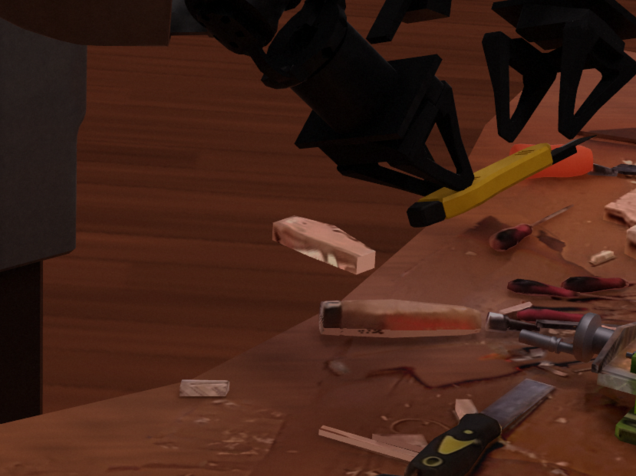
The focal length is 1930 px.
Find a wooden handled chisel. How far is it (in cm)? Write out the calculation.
Pixel: (437, 316)
Edge pixels: (318, 318), (481, 318)
Apparent span = 481 - 318 = 163 px
True span ≈ 12.5 cm
Depth = focal length × true span / apparent span = 1930 × 12.5 / 163 = 148.0 cm
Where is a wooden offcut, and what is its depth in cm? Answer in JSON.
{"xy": [330, 246], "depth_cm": 158.5}
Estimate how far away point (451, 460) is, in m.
1.243
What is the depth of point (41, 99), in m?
1.649
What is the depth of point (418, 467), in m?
1.228
